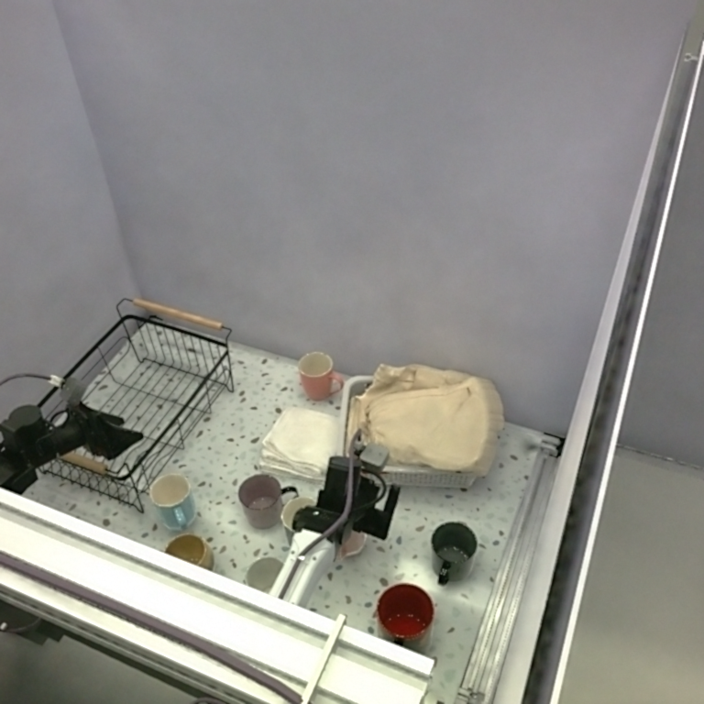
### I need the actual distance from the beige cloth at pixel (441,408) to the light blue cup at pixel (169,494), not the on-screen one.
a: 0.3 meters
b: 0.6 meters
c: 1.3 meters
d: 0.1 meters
b

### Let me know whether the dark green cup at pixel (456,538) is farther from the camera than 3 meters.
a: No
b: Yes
a

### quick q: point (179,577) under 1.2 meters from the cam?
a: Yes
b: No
a

